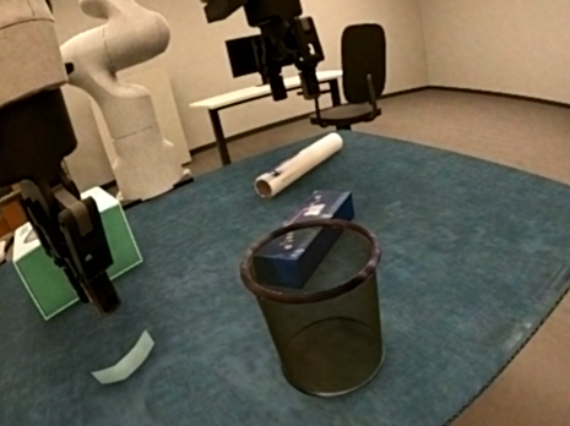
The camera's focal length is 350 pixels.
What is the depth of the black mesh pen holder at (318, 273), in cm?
25.5
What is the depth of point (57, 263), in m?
0.241
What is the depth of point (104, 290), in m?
0.234
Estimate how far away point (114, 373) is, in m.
0.268
